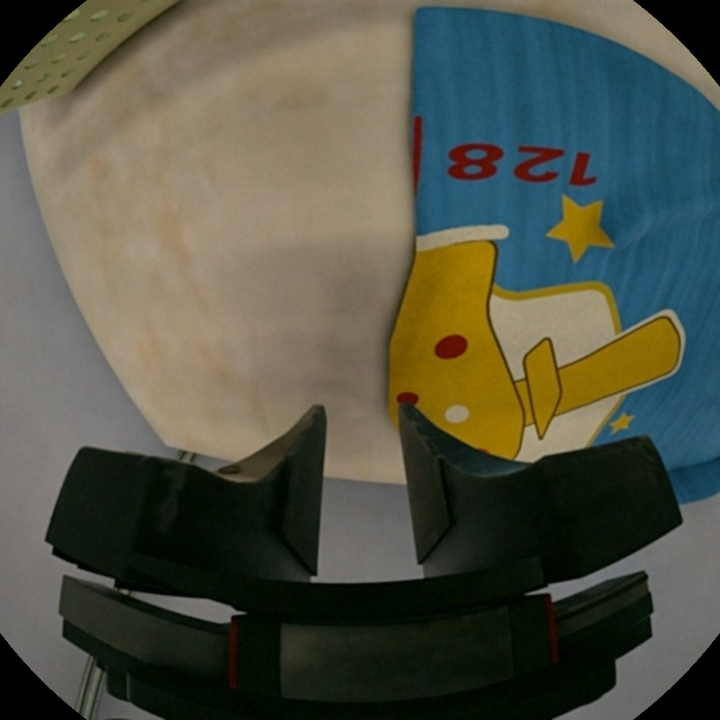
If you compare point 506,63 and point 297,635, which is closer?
point 297,635

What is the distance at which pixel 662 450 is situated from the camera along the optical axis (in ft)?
0.56

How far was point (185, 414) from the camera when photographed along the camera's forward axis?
23.9 cm

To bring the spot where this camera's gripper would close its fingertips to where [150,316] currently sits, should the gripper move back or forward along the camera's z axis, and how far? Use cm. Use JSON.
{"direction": "forward", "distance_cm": 3.4}

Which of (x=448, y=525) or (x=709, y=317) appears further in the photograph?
(x=709, y=317)

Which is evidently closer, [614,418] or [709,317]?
[709,317]

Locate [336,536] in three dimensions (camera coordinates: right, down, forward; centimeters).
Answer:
(-2.4, 17.9, 28.0)

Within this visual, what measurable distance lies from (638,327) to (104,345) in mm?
372

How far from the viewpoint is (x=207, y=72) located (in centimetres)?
7.8

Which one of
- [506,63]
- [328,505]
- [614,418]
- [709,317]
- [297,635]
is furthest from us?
[328,505]

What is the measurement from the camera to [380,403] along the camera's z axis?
0.609ft

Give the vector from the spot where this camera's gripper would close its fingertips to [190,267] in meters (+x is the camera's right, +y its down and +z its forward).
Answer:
(-0.091, -0.068, 0.007)

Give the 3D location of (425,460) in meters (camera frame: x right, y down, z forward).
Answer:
(0.020, 0.030, 0.089)

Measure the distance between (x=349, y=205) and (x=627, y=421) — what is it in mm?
221

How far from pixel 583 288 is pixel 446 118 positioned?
0.09 m

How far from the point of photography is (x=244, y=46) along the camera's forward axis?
0.07 m

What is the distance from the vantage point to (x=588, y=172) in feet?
0.27

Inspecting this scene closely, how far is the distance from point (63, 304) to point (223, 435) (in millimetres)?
201

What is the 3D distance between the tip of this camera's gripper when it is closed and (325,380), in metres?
0.05

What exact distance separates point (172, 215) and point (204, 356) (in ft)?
0.31

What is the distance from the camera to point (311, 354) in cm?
16.9

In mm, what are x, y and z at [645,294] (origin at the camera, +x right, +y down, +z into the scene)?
(137, -31, 103)

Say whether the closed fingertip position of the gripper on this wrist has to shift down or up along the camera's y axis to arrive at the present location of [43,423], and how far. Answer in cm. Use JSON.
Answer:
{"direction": "down", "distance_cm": 3.7}

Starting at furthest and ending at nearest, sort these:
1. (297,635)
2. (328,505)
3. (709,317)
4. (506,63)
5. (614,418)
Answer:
(328,505)
(614,418)
(709,317)
(506,63)
(297,635)

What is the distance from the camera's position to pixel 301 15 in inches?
2.45

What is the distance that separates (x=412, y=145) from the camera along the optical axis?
0.09 meters

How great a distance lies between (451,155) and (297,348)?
0.400 feet
